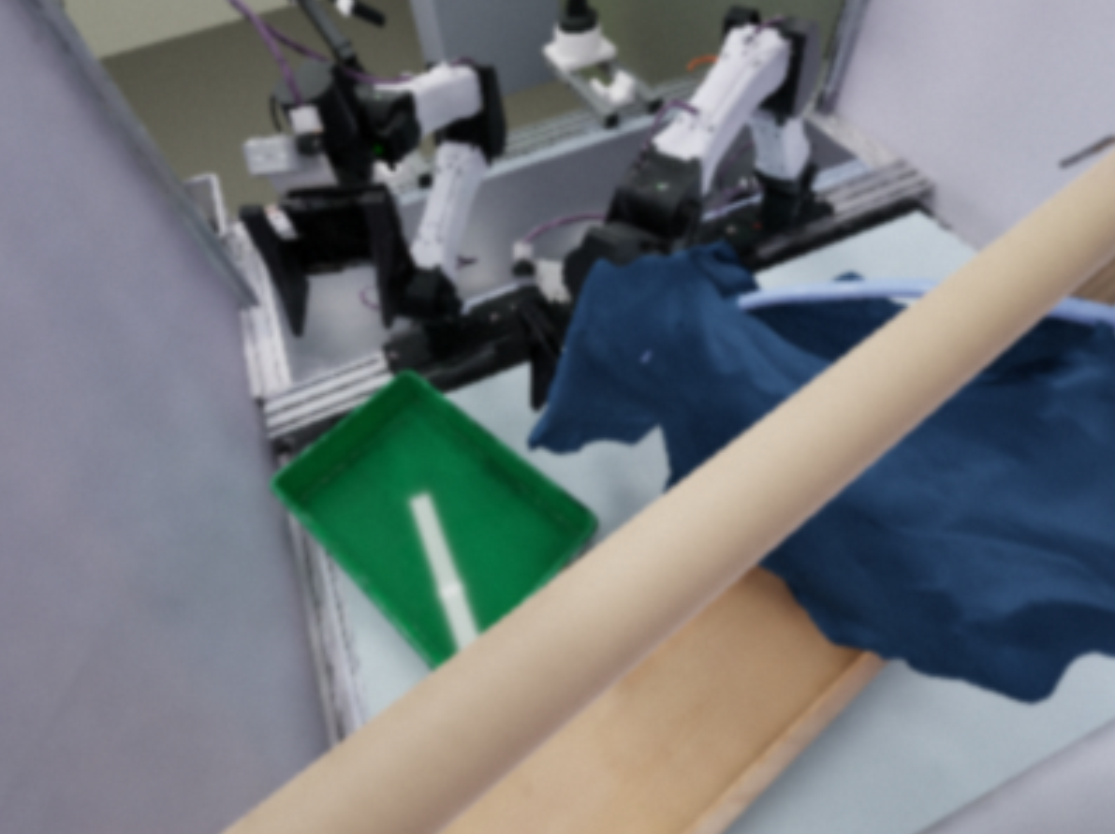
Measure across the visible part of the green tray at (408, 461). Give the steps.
Actual size ~ 24.7 cm
Edges: (353, 581), (505, 444)
Apparent size = sqrt((505 - 353)**2 + (581 - 444)**2) = 205 px
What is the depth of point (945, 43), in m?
0.944
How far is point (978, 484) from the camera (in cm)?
34.8
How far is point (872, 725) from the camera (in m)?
0.599
